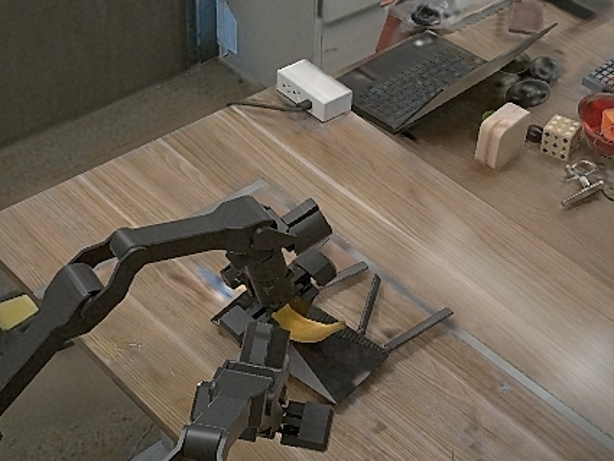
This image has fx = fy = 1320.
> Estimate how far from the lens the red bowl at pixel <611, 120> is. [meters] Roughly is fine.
2.5
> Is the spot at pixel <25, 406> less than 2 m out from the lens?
Nope
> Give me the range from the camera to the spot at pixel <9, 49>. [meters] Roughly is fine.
3.6
